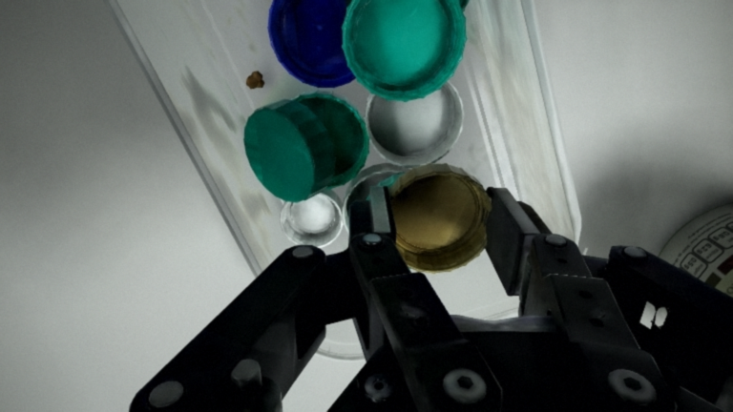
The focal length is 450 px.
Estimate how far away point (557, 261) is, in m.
0.11
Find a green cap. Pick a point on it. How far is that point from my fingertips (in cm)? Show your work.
Where the fingertips would meet: pixel (433, 212), depth ≈ 16.8 cm
Green cap: pixel (289, 142), depth ≈ 16.7 cm
Ahead = object depth - fingertip depth = 16.7 - 16.8 = -0.1 cm
Right of the fingertips ≈ -5.3 cm
Down from the fingertips ≈ -2.6 cm
Straight-line distance = sqrt(ahead^2 + right^2 + down^2) = sqrt((-0.1)^2 + (-5.3)^2 + (-2.6)^2) = 5.9 cm
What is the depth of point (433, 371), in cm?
7.1
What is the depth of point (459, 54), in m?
0.15
